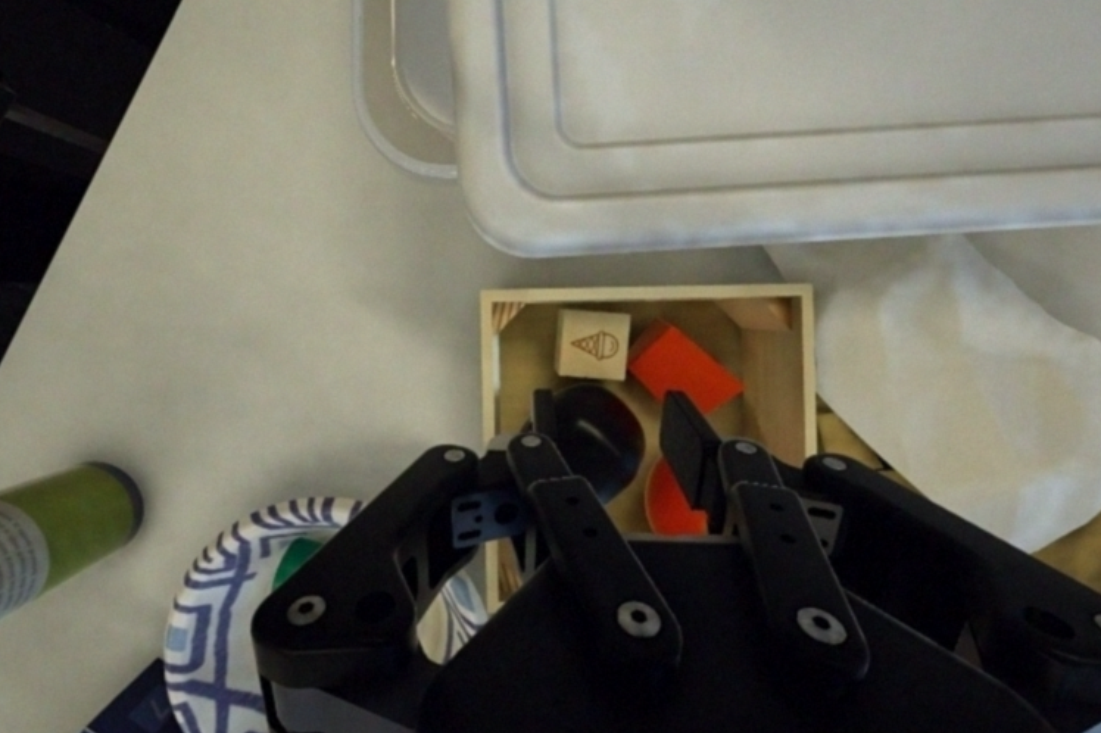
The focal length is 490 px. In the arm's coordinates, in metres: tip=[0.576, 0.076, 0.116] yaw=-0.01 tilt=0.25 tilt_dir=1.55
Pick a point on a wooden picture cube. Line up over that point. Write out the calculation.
Wooden picture cube: pixel (579, 331)
Going straight down, the gripper lands at: (588, 393)
Offset right in the image ≈ -0.004 m
Offset up in the image ≈ 0.026 m
Image right, in the arm's axes = (cos(yaw), sin(yaw)) = (cos(-0.01), sin(-0.01)) = (1.000, -0.010)
Image up, in the arm's axes = (-sin(yaw), cos(yaw)) = (0.010, 1.000)
Move = offset right * image right + offset up * image up = -0.004 * (1.000, -0.010) + 0.026 * (0.010, 1.000) = (-0.004, 0.026) m
Target = tip + move = (0.576, 0.076) + (-0.004, 0.026) = (0.572, 0.102) m
Distance to move = sqrt((-0.004)^2 + 0.026^2) = 0.026 m
Lined up before the move (within 0.02 m)? 0.026 >= 0.02, so no
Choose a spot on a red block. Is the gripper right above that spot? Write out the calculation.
Red block: pixel (668, 364)
Going straight down, the gripper lands at: (588, 393)
Offset right in the image ≈ 0.036 m
Offset up in the image ≈ 0.012 m
Image right, in the arm's axes = (cos(yaw), sin(yaw)) = (cos(-0.01), sin(-0.01)) = (1.000, -0.010)
Image up, in the arm's axes = (-sin(yaw), cos(yaw)) = (0.010, 1.000)
Move = offset right * image right + offset up * image up = 0.036 * (1.000, -0.010) + 0.012 * (0.010, 1.000) = (0.036, 0.012) m
Target = tip + move = (0.576, 0.076) + (0.036, 0.012) = (0.612, 0.088) m
Distance to move = sqrt(0.036^2 + 0.012^2) = 0.038 m
Lined up (within 0.02 m)? 0.038 >= 0.02, so no
